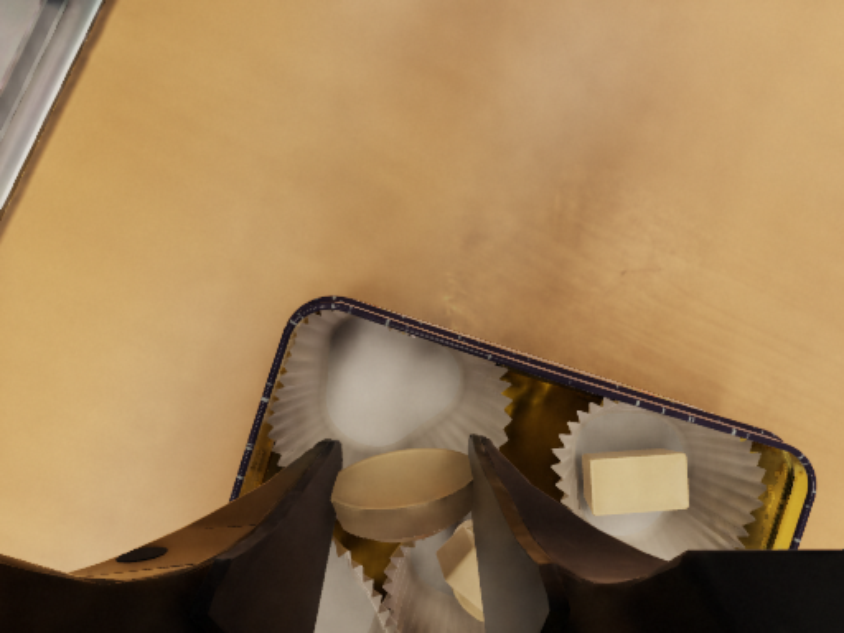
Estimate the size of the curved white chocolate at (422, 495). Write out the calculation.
True span ≈ 3.7 cm
Edge pixels: (331, 495), (473, 495)
Span in the image = 473 - 331 = 142 px
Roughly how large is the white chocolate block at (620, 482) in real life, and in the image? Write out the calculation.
True span ≈ 3.8 cm
Edge pixels: (583, 485), (687, 478)
Span in the image = sqrt((687 - 583)^2 + (485 - 478)^2) = 104 px
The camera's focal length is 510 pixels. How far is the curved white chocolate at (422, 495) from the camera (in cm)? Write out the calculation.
Depth = focal length * true span / span in the image = 510 * 3.7 / 142 = 13.3 cm
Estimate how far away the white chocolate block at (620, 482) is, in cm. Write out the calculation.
Depth = focal length * true span / span in the image = 510 * 3.8 / 104 = 18.6 cm
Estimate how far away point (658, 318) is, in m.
0.210
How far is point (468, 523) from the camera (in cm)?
19.3
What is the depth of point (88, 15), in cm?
19.2
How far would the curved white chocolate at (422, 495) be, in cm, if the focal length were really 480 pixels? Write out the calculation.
Depth = focal length * true span / span in the image = 480 * 3.7 / 142 = 12.5 cm
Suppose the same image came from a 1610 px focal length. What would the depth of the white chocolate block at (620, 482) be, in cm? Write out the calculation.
Depth = focal length * true span / span in the image = 1610 * 3.8 / 104 = 58.8 cm
